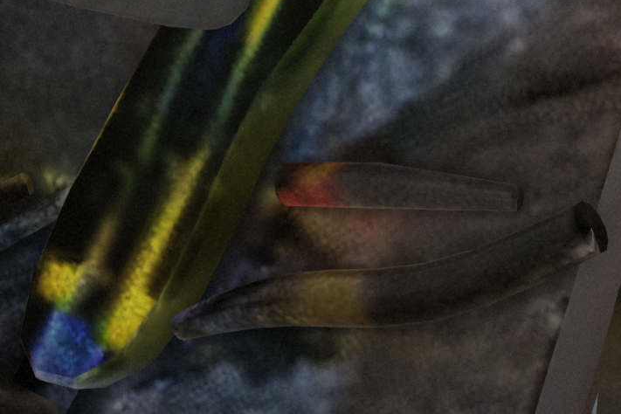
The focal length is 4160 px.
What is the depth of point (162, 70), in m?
0.979
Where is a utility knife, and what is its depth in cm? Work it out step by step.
Pixel: (148, 268)
Edges: (128, 81), (265, 159)
Apparent size = sqrt((265 - 128)^2 + (159 - 81)^2) = 158 px
True size ≈ 3.8 cm
Depth = focal length * true size / apparent size = 4160 * 3.8 / 158 = 100.1 cm
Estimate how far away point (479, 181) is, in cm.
94.4
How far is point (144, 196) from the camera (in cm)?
98.1
